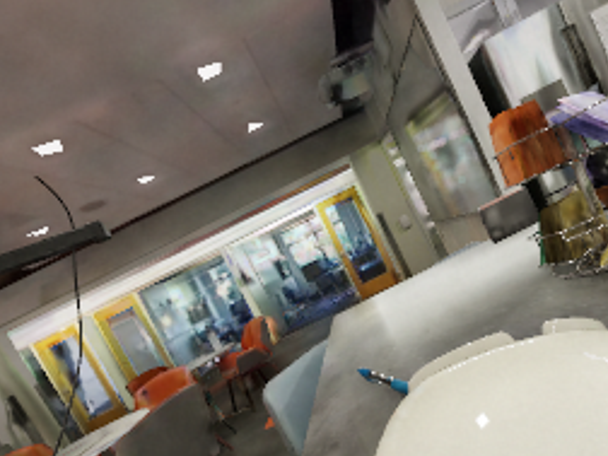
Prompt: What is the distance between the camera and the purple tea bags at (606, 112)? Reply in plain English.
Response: The camera depth at the purple tea bags at (606, 112) is 359 mm.

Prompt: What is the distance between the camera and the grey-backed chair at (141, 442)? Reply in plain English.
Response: The camera depth at the grey-backed chair at (141, 442) is 1738 mm.

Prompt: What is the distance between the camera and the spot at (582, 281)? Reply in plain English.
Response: The camera depth at the spot at (582, 281) is 370 mm.

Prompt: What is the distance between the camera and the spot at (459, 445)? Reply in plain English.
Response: The camera depth at the spot at (459, 445) is 74 mm.

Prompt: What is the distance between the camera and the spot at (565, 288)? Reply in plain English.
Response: The camera depth at the spot at (565, 288) is 376 mm.

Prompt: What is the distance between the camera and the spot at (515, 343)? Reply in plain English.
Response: The camera depth at the spot at (515, 343) is 92 mm.

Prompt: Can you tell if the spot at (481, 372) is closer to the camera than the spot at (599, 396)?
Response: nope

